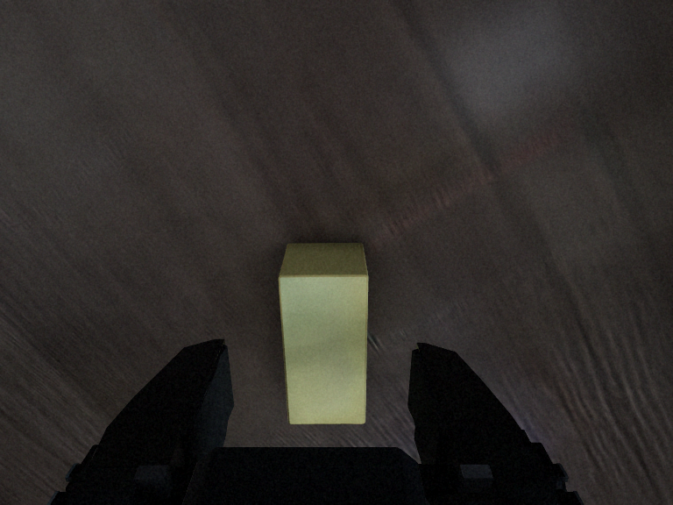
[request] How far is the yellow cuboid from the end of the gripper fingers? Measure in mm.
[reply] approximately 20 mm
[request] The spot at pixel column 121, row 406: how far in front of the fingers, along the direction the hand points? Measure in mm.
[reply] approximately 48 mm
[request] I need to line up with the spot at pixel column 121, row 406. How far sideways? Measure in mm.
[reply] 91 mm left
